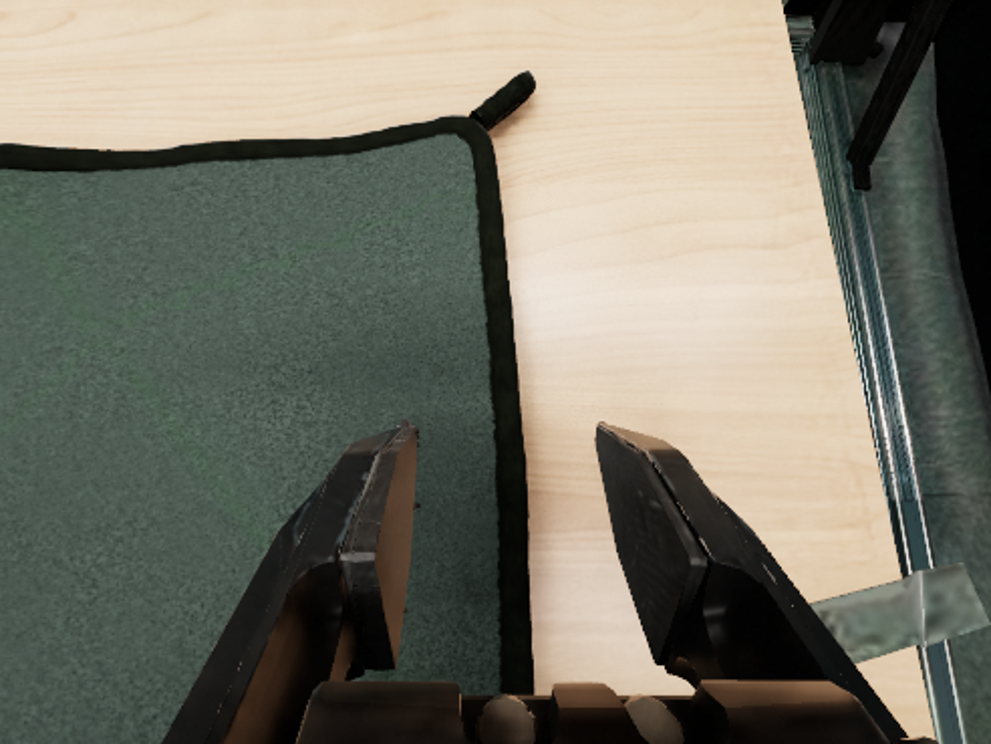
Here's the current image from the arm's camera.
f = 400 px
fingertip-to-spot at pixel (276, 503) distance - 0.09 metres
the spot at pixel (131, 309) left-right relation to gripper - left
